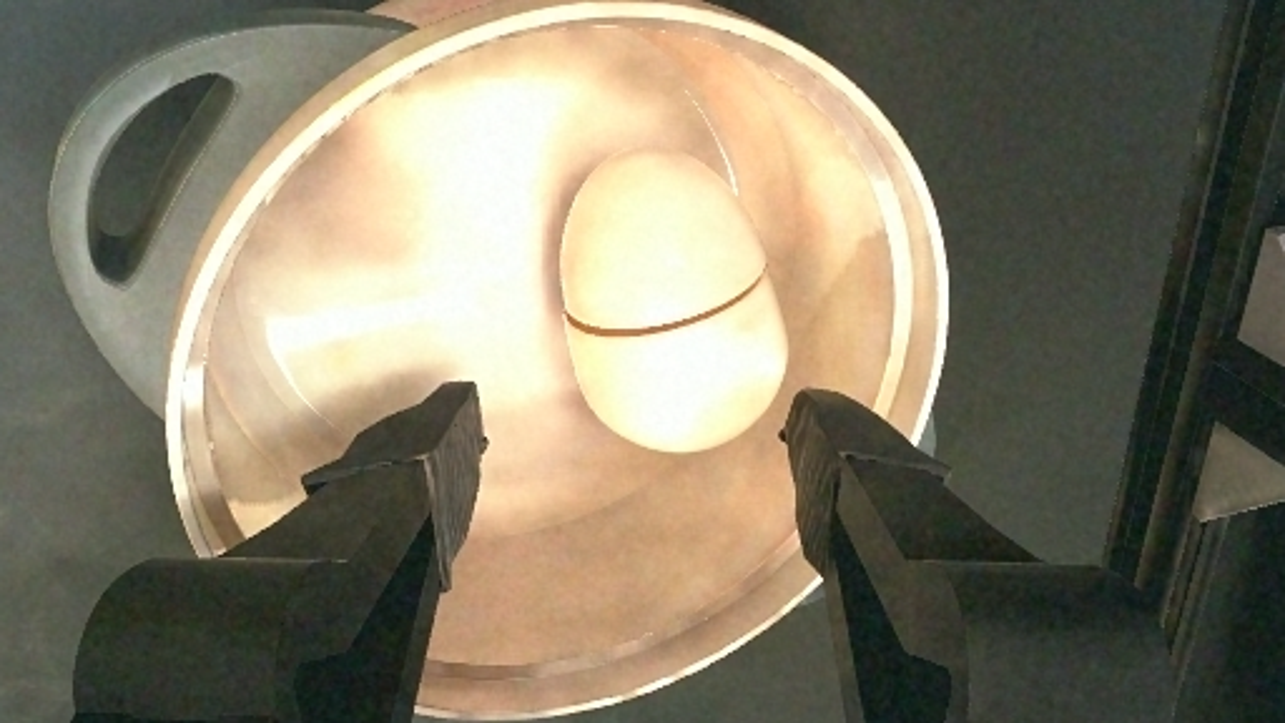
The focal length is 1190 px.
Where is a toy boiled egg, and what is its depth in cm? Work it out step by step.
Location: (721, 380)
Edge pixels: (582, 391), (787, 347)
Span in the image = √((787 − 582)² + (391 − 347)²) = 210 px
Physical span ≈ 3.6 cm
Distance = focal length × physical span ÷ span in the image = 1190 × 3.6 ÷ 210 = 20.4 cm
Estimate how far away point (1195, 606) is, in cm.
31.5
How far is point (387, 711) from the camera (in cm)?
15.0
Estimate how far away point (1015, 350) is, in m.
0.275
